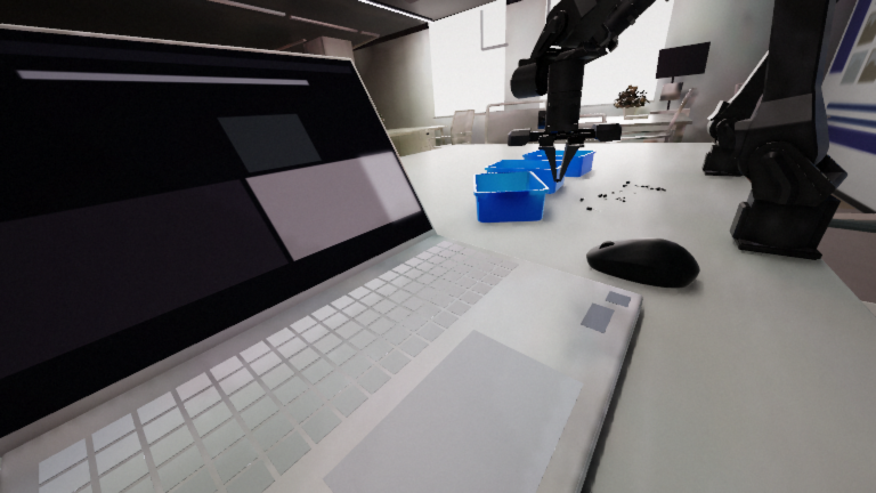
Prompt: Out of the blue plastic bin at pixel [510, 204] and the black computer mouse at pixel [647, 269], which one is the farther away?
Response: The blue plastic bin

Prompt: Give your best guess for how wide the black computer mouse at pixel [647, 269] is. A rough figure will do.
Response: 5cm

